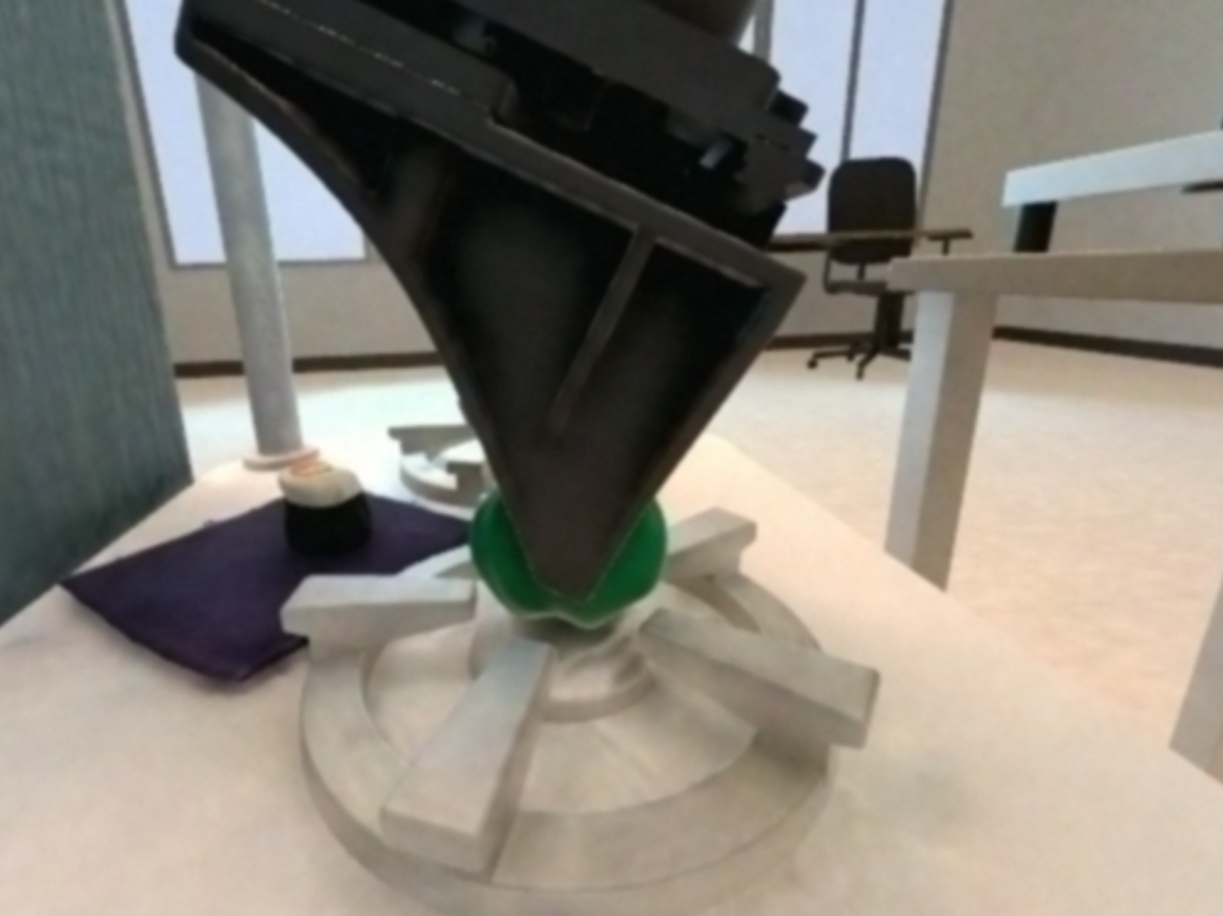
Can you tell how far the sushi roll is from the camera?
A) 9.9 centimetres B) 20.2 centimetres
B)
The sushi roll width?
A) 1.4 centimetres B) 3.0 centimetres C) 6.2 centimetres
B)
